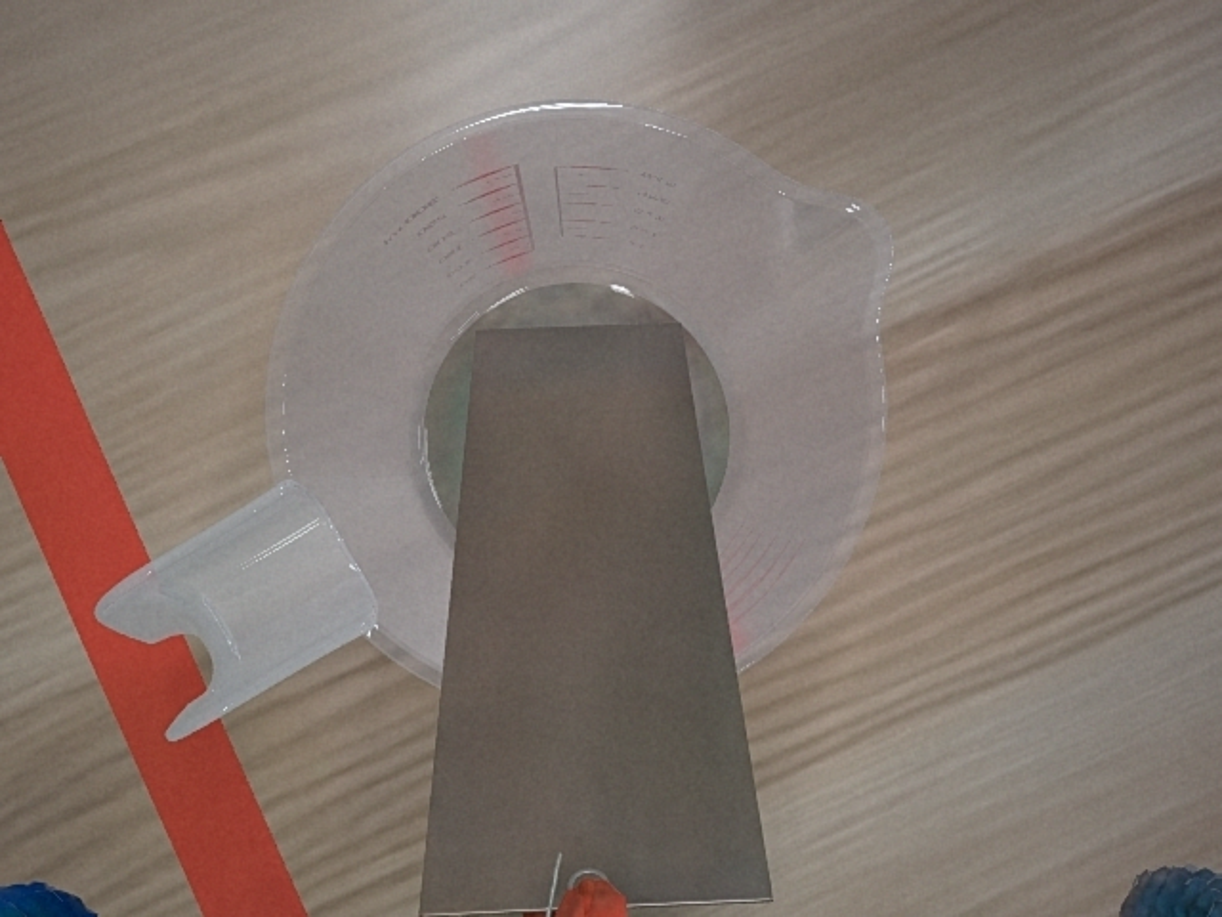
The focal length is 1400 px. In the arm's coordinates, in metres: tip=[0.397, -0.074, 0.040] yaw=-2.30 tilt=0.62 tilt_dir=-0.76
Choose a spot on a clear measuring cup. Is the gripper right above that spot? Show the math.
Clear measuring cup: at (602, 195)
Spot straight below the gripper: (596, 734)
Offset right in the image: about 0.001 m
Offset up in the image: about 0.087 m
Image right, in the arm's axes = (cos(yaw), sin(yaw)) = (cos(-2.30), sin(-2.30)) = (-0.666, -0.746)
Image up, in the arm's axes = (-sin(yaw), cos(yaw)) = (0.746, -0.666)
Move = offset right * image right + offset up * image up = 0.001 * (-0.666, -0.746) + 0.087 * (0.746, -0.666) = (0.064, -0.059) m
Target = tip + move = (0.397, -0.074) + (0.064, -0.059) = (0.461, -0.133) m
Length of the move = sqrt(0.064^2 + (-0.059)^2) = 0.087 m
Lined up (within 0.02 m)? 0.087 >= 0.02, so no
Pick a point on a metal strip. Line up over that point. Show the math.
Metal strip: at (602, 528)
Spot straight below the gripper: (596, 734)
Offset right in the image: about 0.002 m
Offset up in the image: about 0.028 m
Image right, in the arm's axes = (cos(yaw), sin(yaw)) = (cos(-2.30), sin(-2.30)) = (-0.666, -0.746)
Image up, in the arm's axes = (-sin(yaw), cos(yaw)) = (0.746, -0.666)
Move = offset right * image right + offset up * image up = 0.002 * (-0.666, -0.746) + 0.028 * (0.746, -0.666) = (0.020, -0.020) m
Target = tip + move = (0.397, -0.074) + (0.020, -0.020) = (0.417, -0.094) m
Length of the move = sqrt(0.020^2 + (-0.020)^2) = 0.028 m
Lined up before the move (within 0.02 m)? 0.028 >= 0.02, so no
